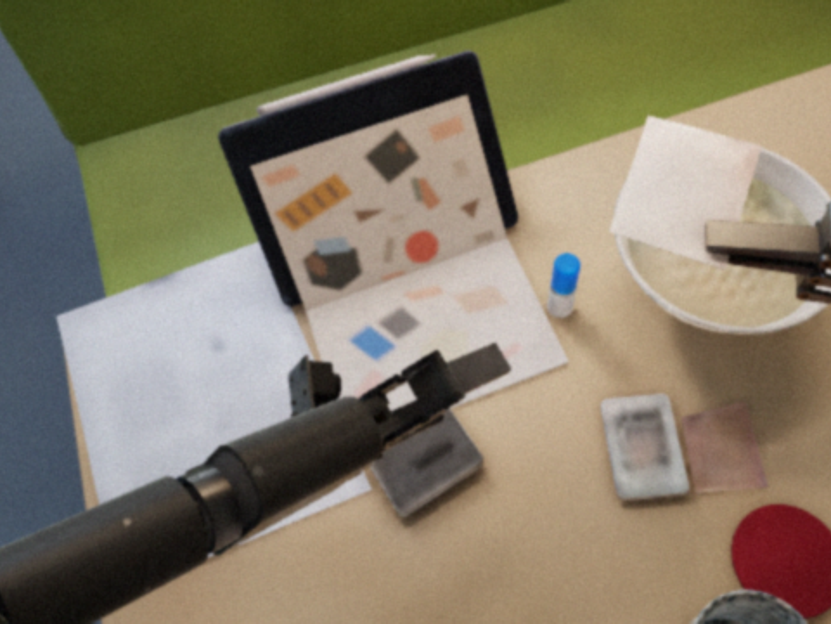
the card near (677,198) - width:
0.077 m
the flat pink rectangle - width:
0.063 m
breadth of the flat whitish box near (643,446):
0.063 m
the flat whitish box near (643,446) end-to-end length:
0.091 m
